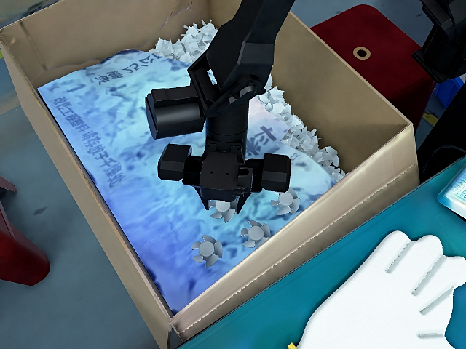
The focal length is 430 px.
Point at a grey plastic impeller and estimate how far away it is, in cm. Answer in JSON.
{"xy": [212, 249], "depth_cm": 62.9}
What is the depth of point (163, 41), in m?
0.867
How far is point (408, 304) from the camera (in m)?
0.469
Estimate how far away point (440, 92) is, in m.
1.526
